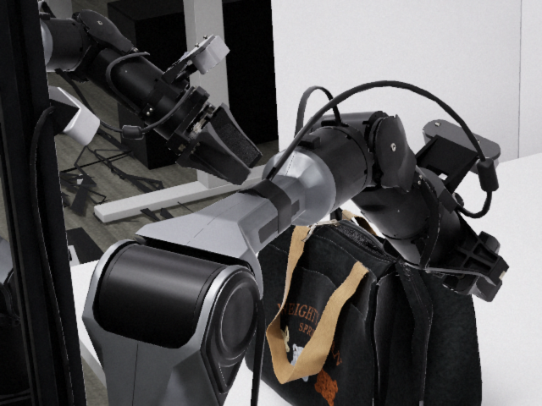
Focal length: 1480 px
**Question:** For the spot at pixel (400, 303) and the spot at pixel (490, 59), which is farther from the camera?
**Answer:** The spot at pixel (490, 59) is deeper.

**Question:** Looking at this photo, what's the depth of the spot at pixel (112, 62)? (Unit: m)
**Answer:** The depth is 1.59 metres.

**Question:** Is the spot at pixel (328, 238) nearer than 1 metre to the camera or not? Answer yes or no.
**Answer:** No

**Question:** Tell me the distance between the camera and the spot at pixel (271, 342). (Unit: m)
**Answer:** About 1.60 metres from the camera.

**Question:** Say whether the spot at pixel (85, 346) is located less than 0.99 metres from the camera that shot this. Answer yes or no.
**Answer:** No

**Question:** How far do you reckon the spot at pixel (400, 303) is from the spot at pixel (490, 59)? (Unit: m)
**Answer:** They're about 0.77 metres apart.

